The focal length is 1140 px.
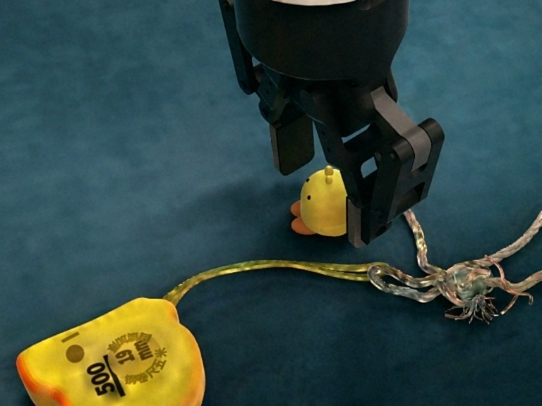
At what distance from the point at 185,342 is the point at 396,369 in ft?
0.34

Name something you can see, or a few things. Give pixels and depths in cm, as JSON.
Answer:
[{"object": "knotted rope", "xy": [459, 293], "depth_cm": 56.0}]

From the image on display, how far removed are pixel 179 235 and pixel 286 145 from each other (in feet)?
0.25

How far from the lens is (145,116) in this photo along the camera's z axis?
66.2 centimetres

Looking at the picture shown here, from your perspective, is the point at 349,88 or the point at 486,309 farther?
the point at 486,309

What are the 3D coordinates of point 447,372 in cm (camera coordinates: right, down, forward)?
(8.4, 8.1, 54.4)

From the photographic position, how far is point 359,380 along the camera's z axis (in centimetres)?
54.5

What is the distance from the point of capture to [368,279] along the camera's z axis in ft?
1.89

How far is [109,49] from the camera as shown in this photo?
2.294 feet

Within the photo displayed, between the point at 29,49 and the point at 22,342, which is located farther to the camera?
the point at 29,49

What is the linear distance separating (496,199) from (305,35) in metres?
0.20

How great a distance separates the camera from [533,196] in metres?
0.61

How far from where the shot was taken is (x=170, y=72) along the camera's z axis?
2.241ft

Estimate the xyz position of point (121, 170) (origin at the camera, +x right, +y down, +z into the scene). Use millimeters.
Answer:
(-84, -18, 638)

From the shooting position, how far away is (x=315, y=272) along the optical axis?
58.6 cm

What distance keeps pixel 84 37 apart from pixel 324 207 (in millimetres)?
219

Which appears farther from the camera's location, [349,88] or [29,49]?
[29,49]

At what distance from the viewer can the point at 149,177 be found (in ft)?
2.08
